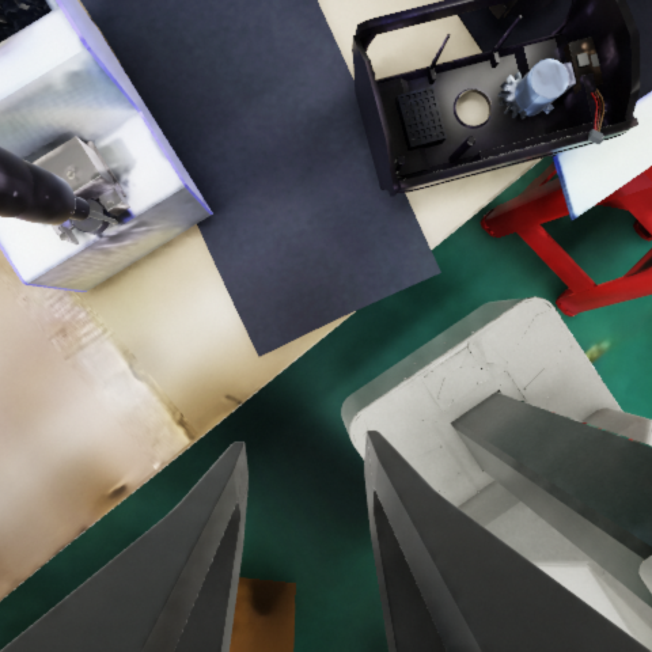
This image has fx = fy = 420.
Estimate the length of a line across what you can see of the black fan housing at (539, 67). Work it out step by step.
Physical size ≈ 19.4 cm
Endpoints: (360, 113), (639, 42)
Size in pixels = √((639 - 360)² + (113 - 42)²) = 288 px
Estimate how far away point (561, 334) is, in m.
0.857
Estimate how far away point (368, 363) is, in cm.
108.9
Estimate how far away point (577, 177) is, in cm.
36.0
